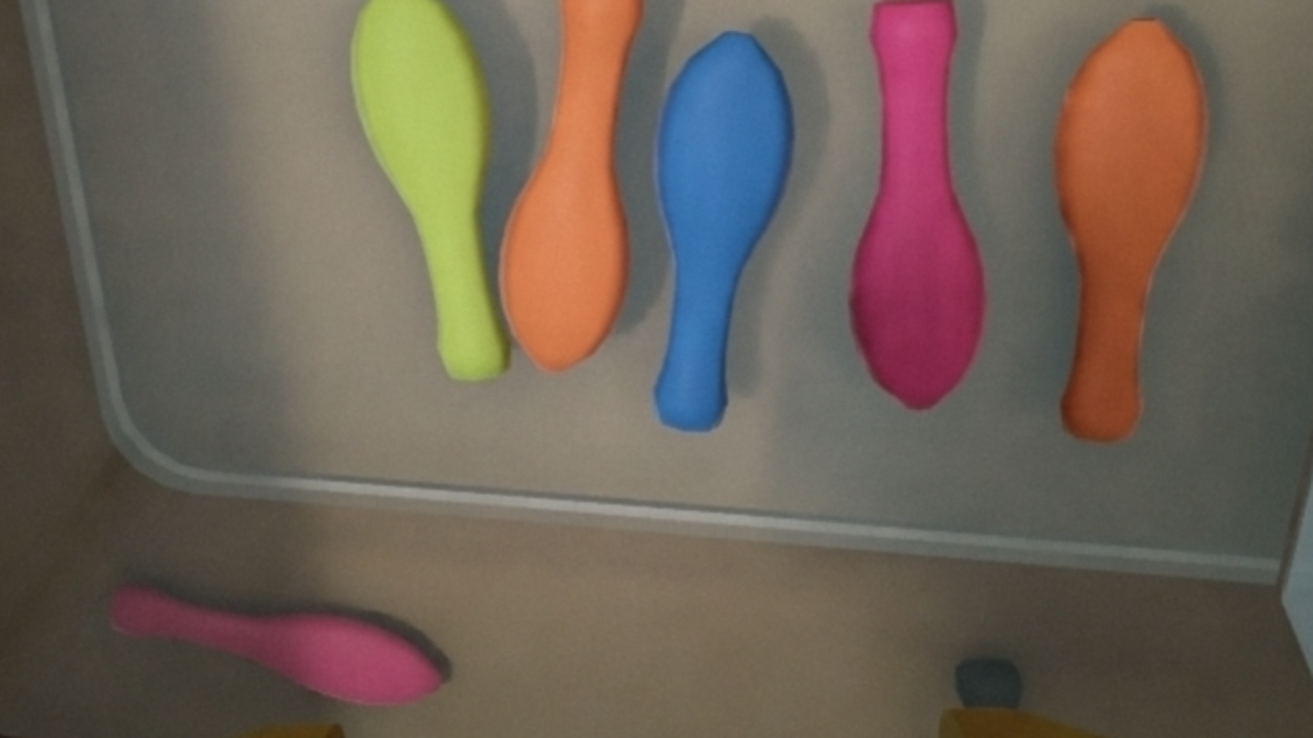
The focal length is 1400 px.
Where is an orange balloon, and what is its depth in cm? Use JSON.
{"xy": [1142, 141], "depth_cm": 14.3}
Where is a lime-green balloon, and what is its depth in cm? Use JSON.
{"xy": [439, 91], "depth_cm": 15.2}
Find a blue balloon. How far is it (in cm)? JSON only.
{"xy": [733, 123], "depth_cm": 14.8}
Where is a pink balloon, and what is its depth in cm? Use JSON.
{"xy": [935, 251], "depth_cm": 15.2}
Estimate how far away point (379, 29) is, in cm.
15.0
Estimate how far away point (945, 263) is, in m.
0.152
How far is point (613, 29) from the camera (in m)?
0.146
